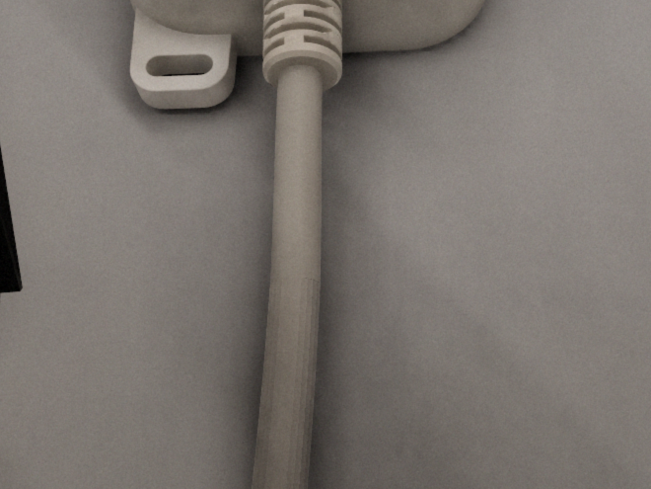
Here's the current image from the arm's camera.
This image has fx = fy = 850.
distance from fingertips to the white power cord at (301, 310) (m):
0.038
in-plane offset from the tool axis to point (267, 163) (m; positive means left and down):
(0.019, 0.025)
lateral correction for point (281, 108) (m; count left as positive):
0.014
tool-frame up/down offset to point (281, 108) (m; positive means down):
0.010
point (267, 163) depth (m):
0.146
